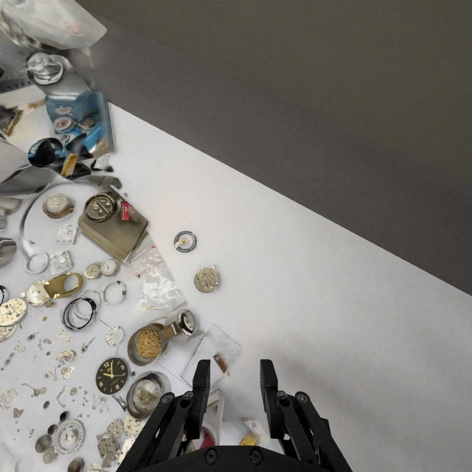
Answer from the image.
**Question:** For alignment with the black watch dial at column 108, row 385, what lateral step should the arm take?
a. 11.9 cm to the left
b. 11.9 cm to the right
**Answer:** a

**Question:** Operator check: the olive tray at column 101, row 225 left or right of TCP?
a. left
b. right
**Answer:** a

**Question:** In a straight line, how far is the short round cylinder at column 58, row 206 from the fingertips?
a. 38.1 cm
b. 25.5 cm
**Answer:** b

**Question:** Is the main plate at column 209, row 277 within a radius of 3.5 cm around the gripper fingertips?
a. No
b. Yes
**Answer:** a

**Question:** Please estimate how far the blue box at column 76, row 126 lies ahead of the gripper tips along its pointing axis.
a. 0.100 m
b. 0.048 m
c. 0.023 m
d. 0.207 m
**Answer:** a

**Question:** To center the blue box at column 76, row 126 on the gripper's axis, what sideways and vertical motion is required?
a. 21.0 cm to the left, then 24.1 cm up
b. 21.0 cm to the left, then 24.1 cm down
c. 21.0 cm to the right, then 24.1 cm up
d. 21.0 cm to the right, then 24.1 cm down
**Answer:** a

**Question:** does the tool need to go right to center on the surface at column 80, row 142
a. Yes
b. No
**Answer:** b

